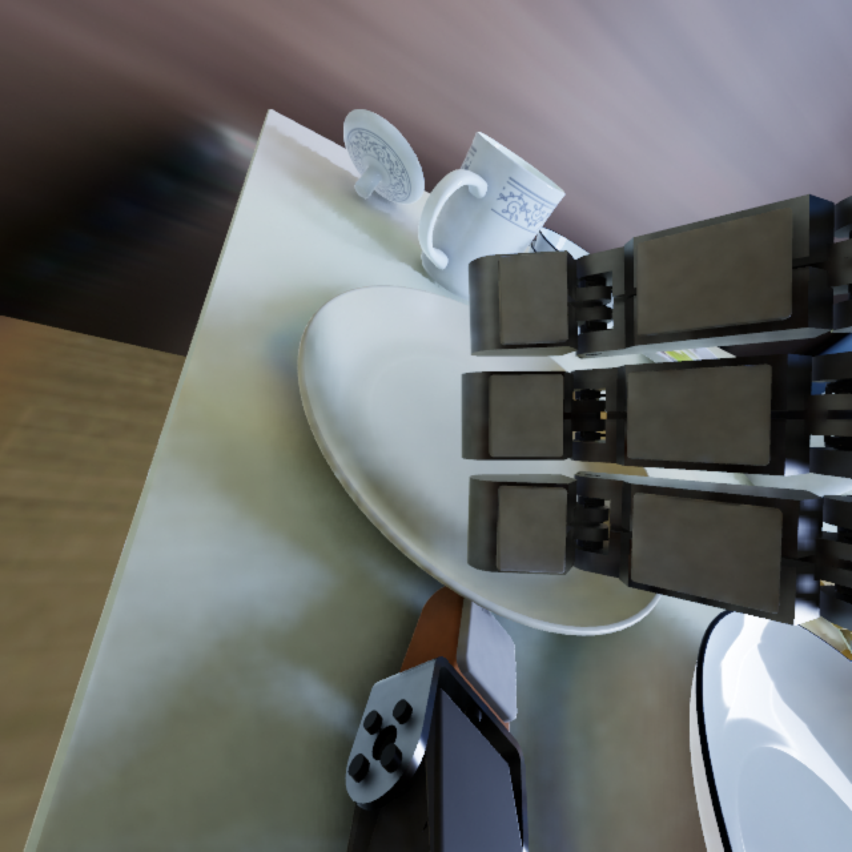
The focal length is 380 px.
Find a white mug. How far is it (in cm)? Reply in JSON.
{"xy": [485, 205], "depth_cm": 27.8}
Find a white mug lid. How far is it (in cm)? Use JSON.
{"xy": [400, 179], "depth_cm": 36.4}
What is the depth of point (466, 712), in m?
0.090
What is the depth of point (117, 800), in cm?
7.3
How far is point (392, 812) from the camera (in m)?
0.066
